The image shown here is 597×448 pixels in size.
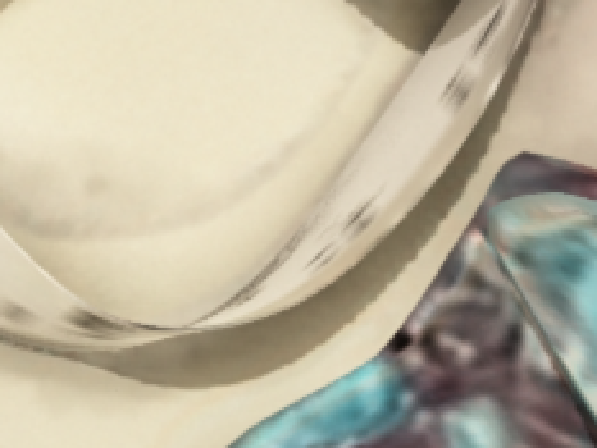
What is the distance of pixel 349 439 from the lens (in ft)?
0.716

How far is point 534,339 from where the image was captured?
0.214m

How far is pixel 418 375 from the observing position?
21.7cm

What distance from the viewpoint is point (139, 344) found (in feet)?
0.699

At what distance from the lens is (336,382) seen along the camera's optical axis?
218 mm

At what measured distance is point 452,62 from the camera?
21.0cm

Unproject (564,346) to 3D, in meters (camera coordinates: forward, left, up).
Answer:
(0.207, -0.029, -0.014)

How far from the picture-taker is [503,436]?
0.704 ft

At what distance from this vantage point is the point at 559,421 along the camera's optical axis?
0.212 meters

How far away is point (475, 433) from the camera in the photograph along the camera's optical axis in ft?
0.708

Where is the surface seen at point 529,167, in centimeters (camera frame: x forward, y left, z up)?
(21.3, -2.6, 0.6)
